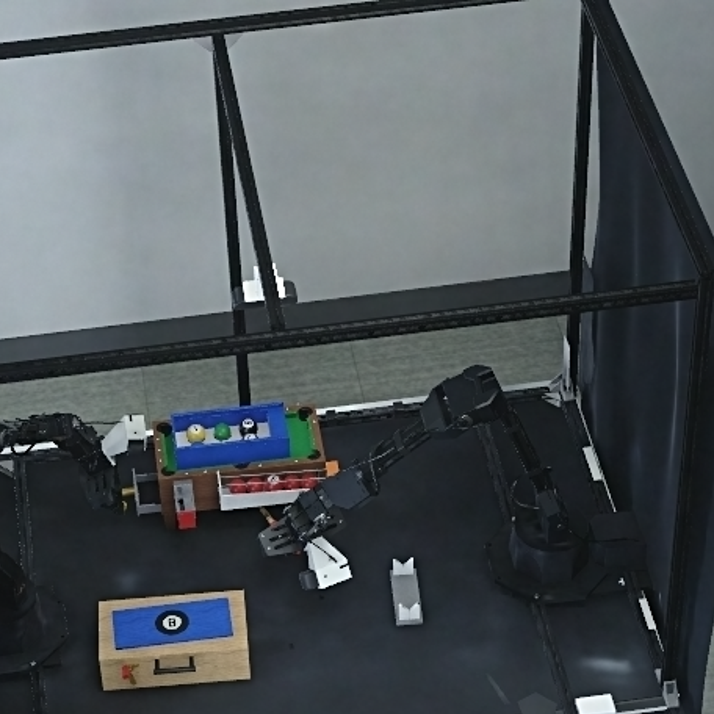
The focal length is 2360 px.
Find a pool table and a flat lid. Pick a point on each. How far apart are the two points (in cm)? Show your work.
Pool table: at (158, 495), depth ~ 414.2 cm
Flat lid: at (165, 616), depth ~ 388.8 cm
Difference in the image plane ~ 18.7 cm
Depth difference = 414.2 - 388.8 = 25.4 cm
Distance = sqrt(difference in the image plane**2 + depth difference**2) = sqrt(18.7**2 + 25.4**2) = 31.5 cm
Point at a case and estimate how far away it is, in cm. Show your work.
Pixel: (221, 656)
Edges: (98, 646), (247, 634)
Apparent size = sqrt((247 - 98)**2 + (646 - 634)**2) = 149 px
Physical size ~ 24.3 cm
Depth = focal length * physical size / apparent size = 2360 * 24.3 / 149 = 384.9 cm
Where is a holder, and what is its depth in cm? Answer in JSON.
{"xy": [411, 592], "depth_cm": 400.4}
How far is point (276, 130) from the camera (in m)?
5.271
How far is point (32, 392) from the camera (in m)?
5.561
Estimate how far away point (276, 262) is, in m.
5.517
